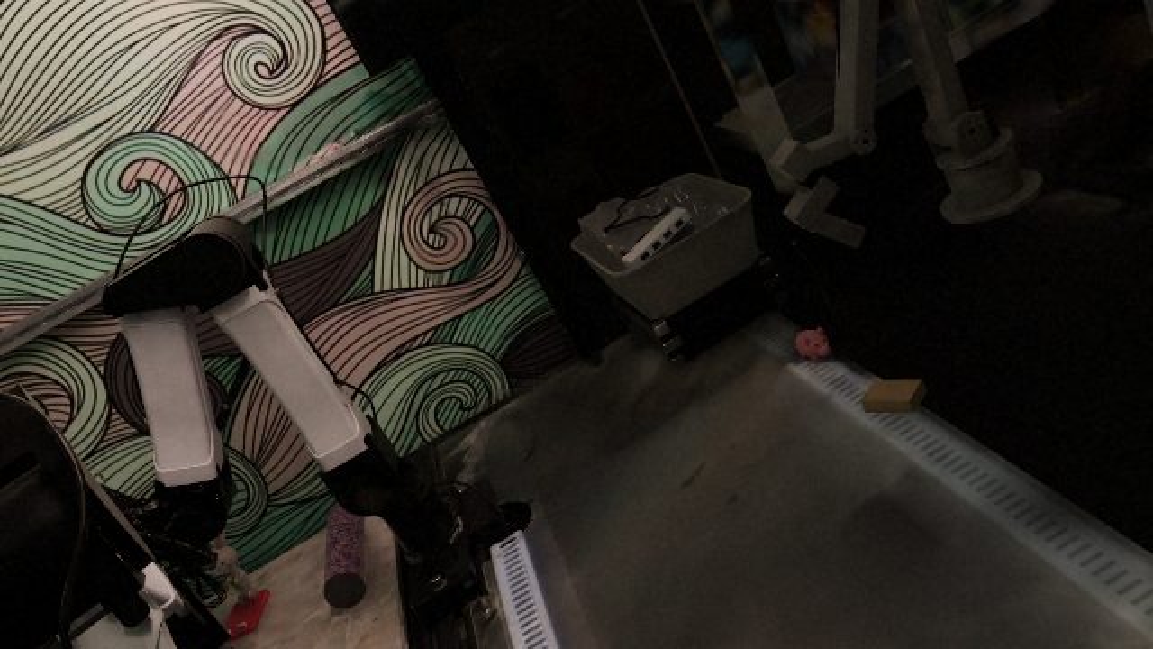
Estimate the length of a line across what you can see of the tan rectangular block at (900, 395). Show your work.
Physical span ≈ 5.3 cm
Opposite edges: (863, 397), (923, 395)
Span in the image = √((923 - 863)² + (397 - 395)²) = 60 px
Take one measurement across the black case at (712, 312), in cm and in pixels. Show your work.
Physical span ≈ 21.8 cm
Opposite edges: (630, 330), (788, 296)
Span in the image = √((788 - 630)² + (330 - 296)²) = 162 px
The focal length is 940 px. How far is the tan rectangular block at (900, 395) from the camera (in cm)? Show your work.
Distance = focal length · physical span / span in the image = 940 · 5.3 / 60 = 83.0 cm
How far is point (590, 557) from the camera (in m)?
0.885
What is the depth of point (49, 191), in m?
1.116
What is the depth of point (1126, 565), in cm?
60.0
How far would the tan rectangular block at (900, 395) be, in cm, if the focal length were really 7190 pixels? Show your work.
Distance = focal length · physical span / span in the image = 7190 · 5.3 / 60 = 635.1 cm
